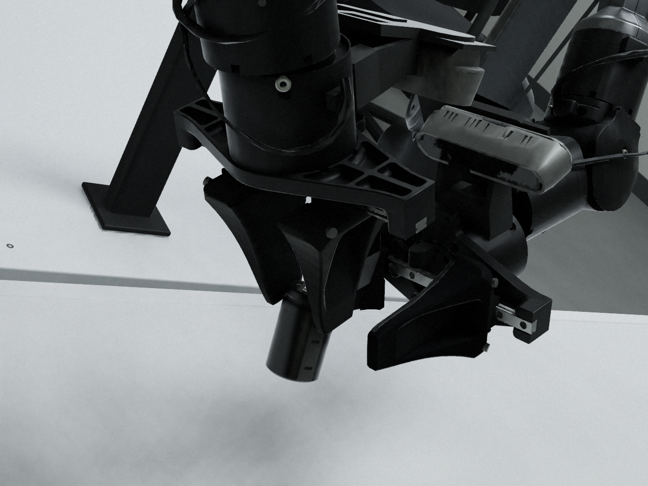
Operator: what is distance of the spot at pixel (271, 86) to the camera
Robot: 40.6 cm
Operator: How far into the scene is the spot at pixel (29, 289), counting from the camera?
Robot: 67.2 cm
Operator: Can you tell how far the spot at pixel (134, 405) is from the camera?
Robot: 62.7 cm
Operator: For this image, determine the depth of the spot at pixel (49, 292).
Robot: 67.9 cm
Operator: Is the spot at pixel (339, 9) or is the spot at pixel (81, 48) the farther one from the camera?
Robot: the spot at pixel (81, 48)
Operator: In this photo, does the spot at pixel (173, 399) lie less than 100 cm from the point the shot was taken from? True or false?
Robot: true
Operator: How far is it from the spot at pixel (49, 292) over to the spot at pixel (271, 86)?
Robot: 33.2 cm
